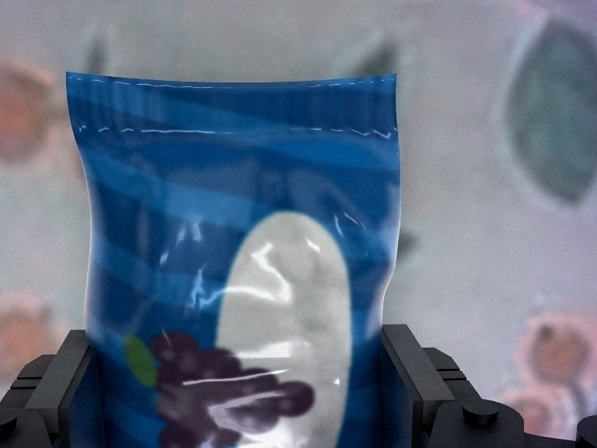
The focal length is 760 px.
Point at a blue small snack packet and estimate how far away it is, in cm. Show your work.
Pixel: (195, 321)
Edges: (88, 259), (396, 259)
Apparent size = 396 - 88 = 308 px
True size ≈ 5.4 cm
Distance = focal length * true size / apparent size = 760 * 5.4 / 308 = 13.3 cm
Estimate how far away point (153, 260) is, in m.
0.125
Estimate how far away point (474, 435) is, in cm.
10.3
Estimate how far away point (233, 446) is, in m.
0.130
